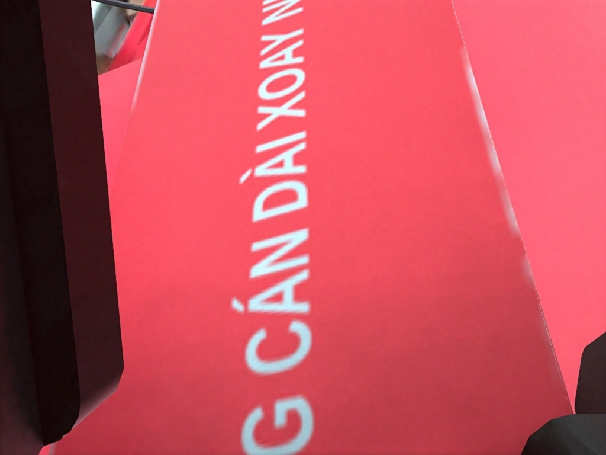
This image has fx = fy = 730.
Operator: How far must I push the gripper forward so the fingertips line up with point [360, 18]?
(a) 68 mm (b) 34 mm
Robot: (a) 68 mm
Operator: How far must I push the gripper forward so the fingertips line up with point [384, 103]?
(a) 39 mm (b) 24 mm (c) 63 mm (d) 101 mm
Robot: (a) 39 mm
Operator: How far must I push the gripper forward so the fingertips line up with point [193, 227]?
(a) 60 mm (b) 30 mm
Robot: (b) 30 mm
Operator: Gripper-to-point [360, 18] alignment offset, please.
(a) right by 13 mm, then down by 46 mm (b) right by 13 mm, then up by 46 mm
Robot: (b) right by 13 mm, then up by 46 mm
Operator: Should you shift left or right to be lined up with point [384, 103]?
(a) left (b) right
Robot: (b) right
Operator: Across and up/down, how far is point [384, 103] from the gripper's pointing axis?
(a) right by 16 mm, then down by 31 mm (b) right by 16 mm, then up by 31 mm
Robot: (b) right by 16 mm, then up by 31 mm
